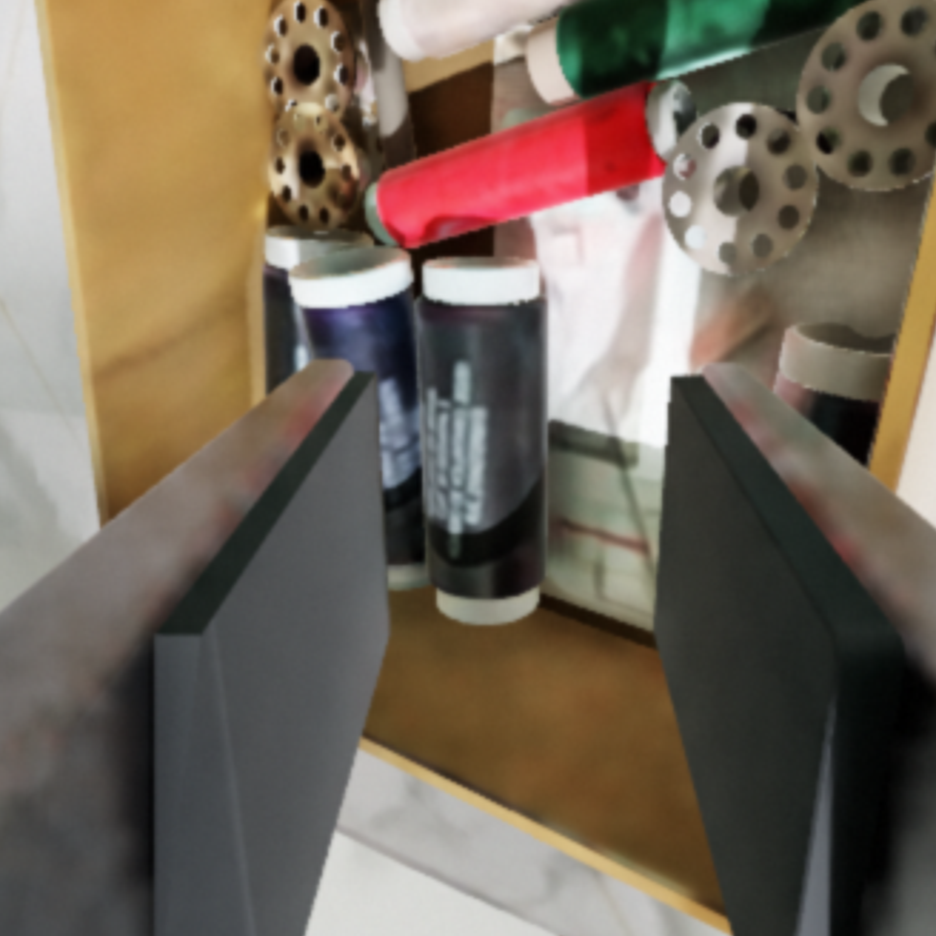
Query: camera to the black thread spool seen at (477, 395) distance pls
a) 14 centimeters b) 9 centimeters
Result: a) 14 centimeters
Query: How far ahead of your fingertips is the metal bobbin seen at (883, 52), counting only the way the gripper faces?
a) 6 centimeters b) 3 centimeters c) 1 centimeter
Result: b) 3 centimeters
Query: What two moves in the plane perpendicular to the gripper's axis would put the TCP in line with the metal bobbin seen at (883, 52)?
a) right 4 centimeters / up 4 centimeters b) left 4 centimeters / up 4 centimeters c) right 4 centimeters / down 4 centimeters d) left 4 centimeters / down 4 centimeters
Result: a) right 4 centimeters / up 4 centimeters
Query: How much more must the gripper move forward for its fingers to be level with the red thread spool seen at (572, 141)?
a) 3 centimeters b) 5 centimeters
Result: b) 5 centimeters
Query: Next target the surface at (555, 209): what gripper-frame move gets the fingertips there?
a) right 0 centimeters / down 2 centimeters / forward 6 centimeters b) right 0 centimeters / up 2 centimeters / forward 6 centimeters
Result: b) right 0 centimeters / up 2 centimeters / forward 6 centimeters
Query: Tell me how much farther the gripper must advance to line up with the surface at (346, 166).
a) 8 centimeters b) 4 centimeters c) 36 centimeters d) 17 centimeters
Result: a) 8 centimeters
